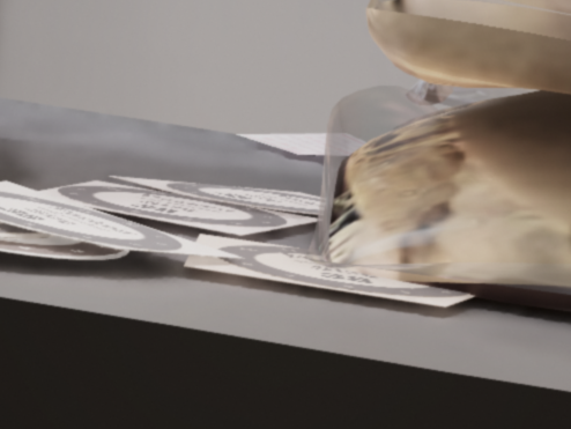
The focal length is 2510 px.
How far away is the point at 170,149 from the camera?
72.8 centimetres

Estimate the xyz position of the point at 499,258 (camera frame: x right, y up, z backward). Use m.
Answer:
(0.042, -0.009, -0.486)

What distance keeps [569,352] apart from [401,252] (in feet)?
0.188

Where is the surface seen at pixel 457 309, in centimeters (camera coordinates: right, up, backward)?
(3.3, -1.8, -48.1)

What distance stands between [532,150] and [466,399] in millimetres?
141

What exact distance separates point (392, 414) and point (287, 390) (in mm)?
18

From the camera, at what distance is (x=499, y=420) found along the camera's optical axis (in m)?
0.406

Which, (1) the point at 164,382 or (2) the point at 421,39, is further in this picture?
(2) the point at 421,39

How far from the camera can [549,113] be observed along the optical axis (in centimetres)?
56.6

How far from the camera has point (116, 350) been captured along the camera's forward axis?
0.415 metres

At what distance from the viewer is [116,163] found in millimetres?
666

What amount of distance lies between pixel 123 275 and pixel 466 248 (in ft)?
0.234

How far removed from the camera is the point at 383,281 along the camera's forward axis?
486 mm

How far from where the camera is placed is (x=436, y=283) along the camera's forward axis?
1.602 feet

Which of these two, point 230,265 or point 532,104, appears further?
point 532,104

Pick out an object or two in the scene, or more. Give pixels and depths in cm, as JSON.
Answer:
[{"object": "paper label scraps", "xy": [277, 140], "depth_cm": 78.4}, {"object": "square white sticker", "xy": [75, 220], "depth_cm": 48.0}]

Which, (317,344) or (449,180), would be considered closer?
(317,344)

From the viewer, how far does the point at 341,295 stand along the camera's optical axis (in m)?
0.477
